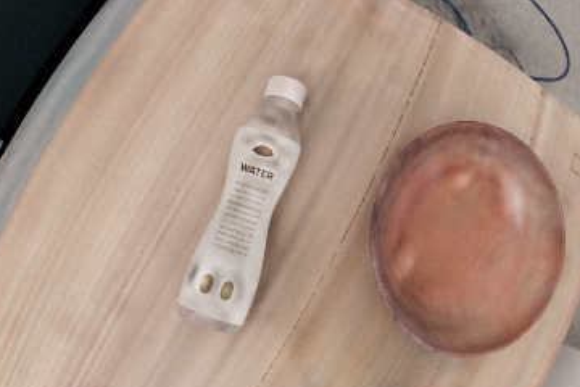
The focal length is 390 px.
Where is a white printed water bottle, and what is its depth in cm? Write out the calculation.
Pixel: (239, 212)
Edges: (205, 327), (281, 98)
Apparent size = √((281 − 205)² + (327 − 98)²) = 241 px
Physical size ≈ 19.4 cm
Depth = focal length × physical size / apparent size = 390 × 19.4 / 241 = 31.4 cm
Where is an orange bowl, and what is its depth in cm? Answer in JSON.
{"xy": [472, 218], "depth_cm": 33.6}
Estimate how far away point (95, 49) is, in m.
0.414
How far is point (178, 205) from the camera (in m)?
0.357
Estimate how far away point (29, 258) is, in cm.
35.2
